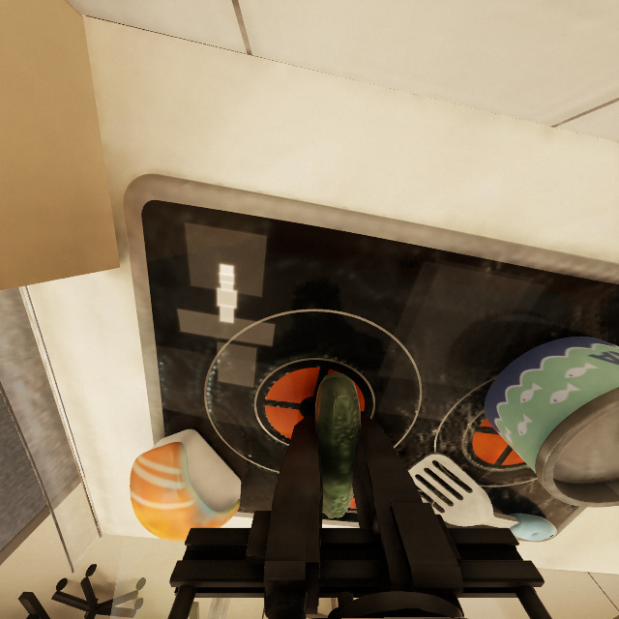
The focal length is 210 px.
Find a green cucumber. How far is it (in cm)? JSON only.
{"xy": [343, 430], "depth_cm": 7.8}
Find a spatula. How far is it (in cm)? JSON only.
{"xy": [541, 528], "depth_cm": 12.8}
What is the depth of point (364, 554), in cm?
6.1
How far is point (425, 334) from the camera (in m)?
0.09
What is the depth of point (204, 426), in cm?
10.9
